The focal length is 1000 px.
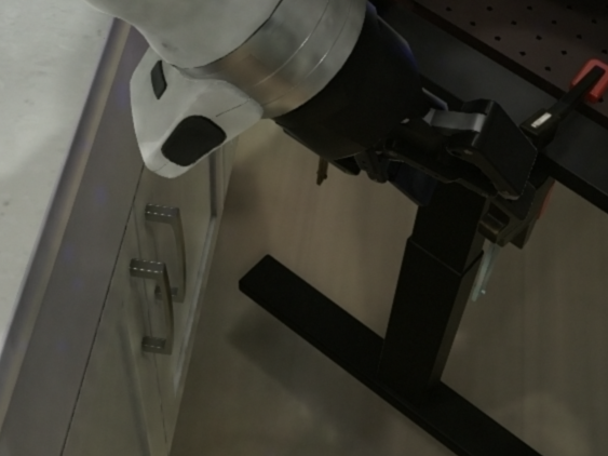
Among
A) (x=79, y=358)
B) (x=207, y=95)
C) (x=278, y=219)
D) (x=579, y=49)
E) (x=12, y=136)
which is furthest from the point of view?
(x=278, y=219)

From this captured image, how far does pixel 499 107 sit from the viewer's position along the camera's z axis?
48.1 cm

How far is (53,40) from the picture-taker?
2.085 feet

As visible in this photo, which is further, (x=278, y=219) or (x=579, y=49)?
(x=278, y=219)

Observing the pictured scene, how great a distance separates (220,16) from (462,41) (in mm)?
476

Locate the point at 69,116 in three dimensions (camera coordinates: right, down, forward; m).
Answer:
(-0.139, -0.066, 0.602)

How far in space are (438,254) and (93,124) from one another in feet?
1.916

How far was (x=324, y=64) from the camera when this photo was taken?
0.438m

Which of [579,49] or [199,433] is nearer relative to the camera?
[579,49]

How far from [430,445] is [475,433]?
4.23 inches

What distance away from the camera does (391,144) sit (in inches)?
20.24

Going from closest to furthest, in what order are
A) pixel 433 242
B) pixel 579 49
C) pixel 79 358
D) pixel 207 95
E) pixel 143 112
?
pixel 207 95, pixel 143 112, pixel 79 358, pixel 579 49, pixel 433 242

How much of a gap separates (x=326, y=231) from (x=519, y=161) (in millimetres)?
1193

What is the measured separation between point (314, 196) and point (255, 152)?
0.139m

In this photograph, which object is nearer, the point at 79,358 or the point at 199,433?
the point at 79,358

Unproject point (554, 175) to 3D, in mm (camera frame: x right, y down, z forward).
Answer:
(200, -42, 787)

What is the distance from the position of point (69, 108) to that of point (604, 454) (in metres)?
1.148

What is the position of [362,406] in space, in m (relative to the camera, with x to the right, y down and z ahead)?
(0.089, 0.273, 1.516)

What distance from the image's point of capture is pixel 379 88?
47.0 centimetres

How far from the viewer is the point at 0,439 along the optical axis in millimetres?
578

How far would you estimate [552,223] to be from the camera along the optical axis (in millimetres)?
1735

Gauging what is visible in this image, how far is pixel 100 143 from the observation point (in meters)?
0.717

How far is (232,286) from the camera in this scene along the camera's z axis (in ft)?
5.325
